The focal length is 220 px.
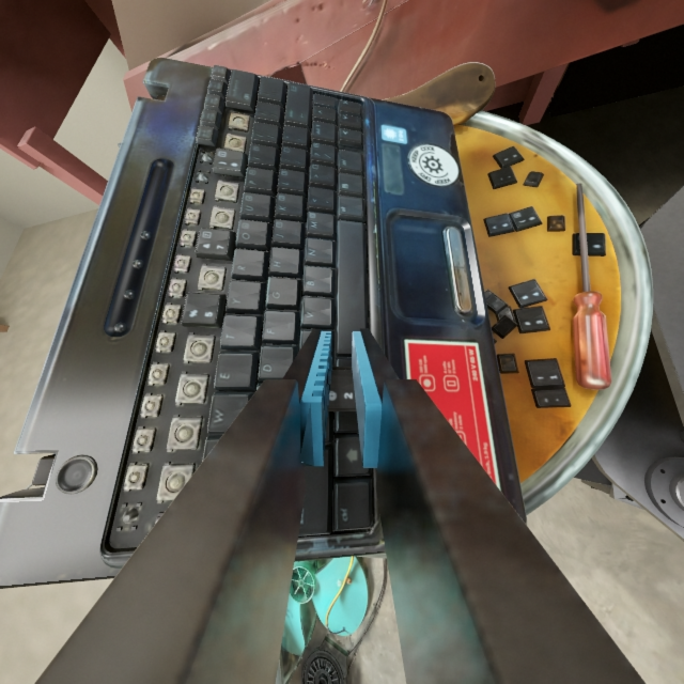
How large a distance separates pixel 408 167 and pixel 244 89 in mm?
122

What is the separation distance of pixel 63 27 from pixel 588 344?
1439 millimetres

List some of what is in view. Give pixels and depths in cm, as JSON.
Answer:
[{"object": "red handled screwdriver", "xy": [586, 344], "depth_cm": 12.9}]

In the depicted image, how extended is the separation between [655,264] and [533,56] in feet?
1.219

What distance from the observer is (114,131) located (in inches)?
42.10

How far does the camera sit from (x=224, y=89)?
0.144 metres

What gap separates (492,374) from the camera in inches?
4.84

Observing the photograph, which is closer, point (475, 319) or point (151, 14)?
point (475, 319)

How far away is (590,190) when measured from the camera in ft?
0.518

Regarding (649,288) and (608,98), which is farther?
(608,98)

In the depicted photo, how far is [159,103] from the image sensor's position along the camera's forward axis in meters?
0.136

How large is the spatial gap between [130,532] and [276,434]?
0.378 ft

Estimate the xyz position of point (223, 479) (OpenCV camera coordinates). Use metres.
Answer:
(-0.011, 0.013, 0.020)

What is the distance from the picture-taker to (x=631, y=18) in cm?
30.4

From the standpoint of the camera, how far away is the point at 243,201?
124 millimetres

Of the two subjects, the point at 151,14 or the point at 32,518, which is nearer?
the point at 32,518

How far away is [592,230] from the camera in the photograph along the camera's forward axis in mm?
154

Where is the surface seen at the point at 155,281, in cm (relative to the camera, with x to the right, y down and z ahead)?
(-9.3, -3.0, 10.8)
